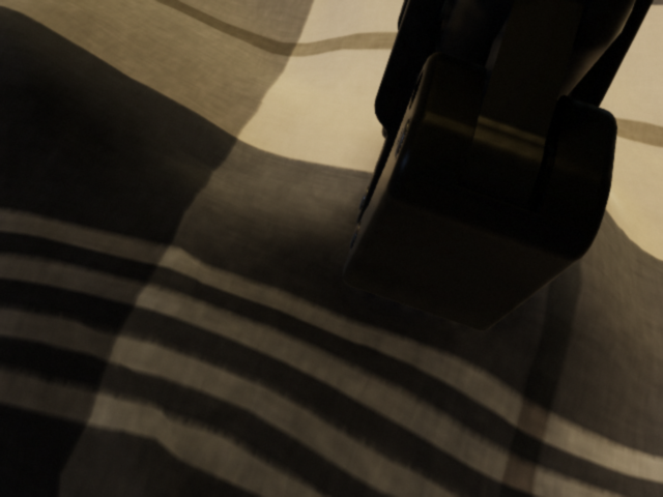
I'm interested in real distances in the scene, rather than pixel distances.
<question>How far is pixel [196, 315] away from pixel [432, 367]?</question>
<answer>Around 0.042 meters</answer>
<question>Estimate the distance between the camera and pixel [495, 181].</question>
<answer>Around 0.138 meters</answer>
<question>Pixel [395, 349] vs pixel [208, 483], which is nearer the lens?</question>
<answer>Pixel [208, 483]</answer>
<question>Work out how far pixel [634, 421] is from the camera's viewpoint.</question>
<answer>Around 0.209 meters</answer>
<question>Order pixel [482, 122] and pixel [432, 367] by distance to the camera: which is closest?</question>
<answer>Pixel [482, 122]</answer>
